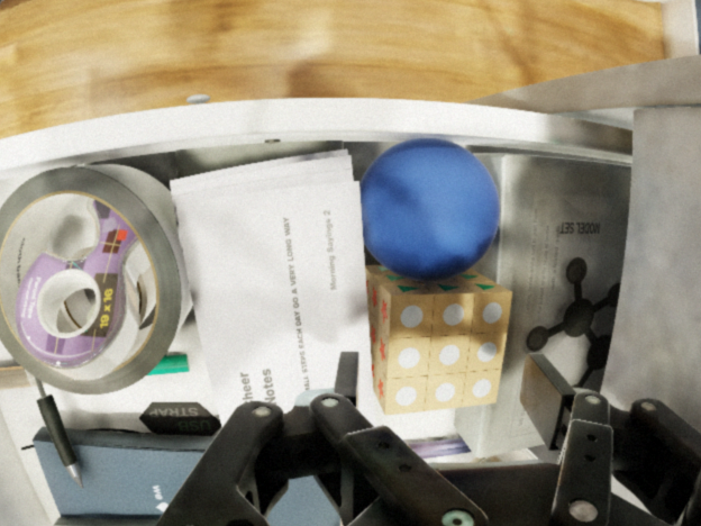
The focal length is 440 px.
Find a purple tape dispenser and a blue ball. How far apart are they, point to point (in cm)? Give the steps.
Purple tape dispenser: at (36, 335), depth ≈ 14.1 cm
Blue ball: at (440, 183), depth ≈ 16.0 cm
Difference in the image plane ≈ 17.0 cm
Depth difference = 16.0 - 14.1 = 1.9 cm
Total distance = sqrt(difference in the image plane^2 + depth difference^2) = sqrt(17.0^2 + 1.9^2) = 17.1 cm
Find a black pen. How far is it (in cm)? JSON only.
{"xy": [64, 454], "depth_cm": 18.7}
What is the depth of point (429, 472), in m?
0.09
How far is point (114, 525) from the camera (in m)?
0.21
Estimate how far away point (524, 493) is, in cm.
8.6
